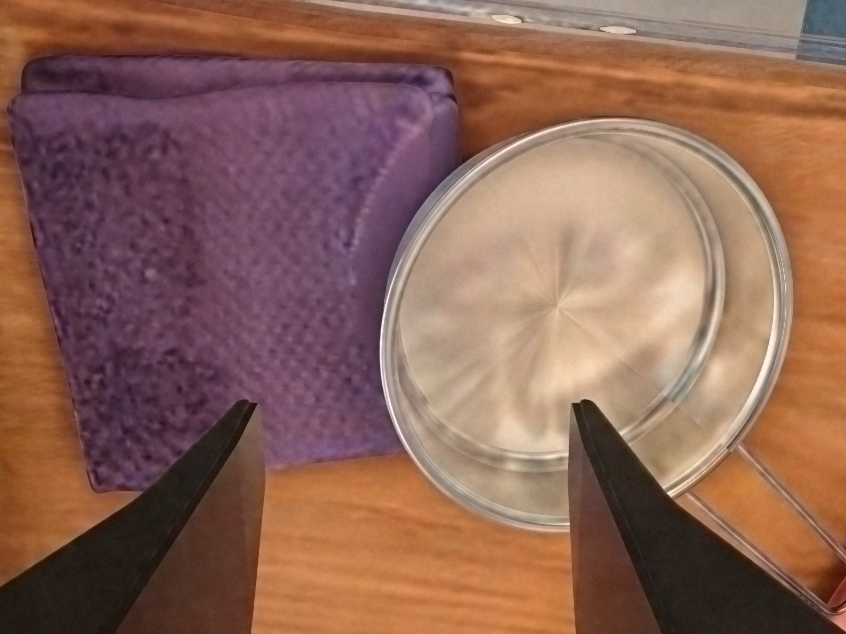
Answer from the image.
Along the line the hand is pointing, how far ahead of the fingertips does the silver metal pot at (543, 275) lie? [inches] Round it.
About 5 inches
lateral delta fingertips to the silver metal pot at (543, 275)
[inches] Round it.
Right: 1 inch
To center the gripper on the spot at pixel (527, 179), go left or right?
Right
Does the spot at pixel (242, 7) appear on the right-hand side relative to the gripper?
No
how to center the jaws on the spot at pixel (80, 28)? left or right, up or down, how much
[inches] Round it.
Left: 3 inches and up: 2 inches
In the direction the gripper is pointing, how far off is the spot at pixel (242, 7)? [inches] Round it.
About 5 inches
Up-down offset from the TCP line to the spot at pixel (242, 7), per the wrist camera? [inches] Round it.
Up: 2 inches
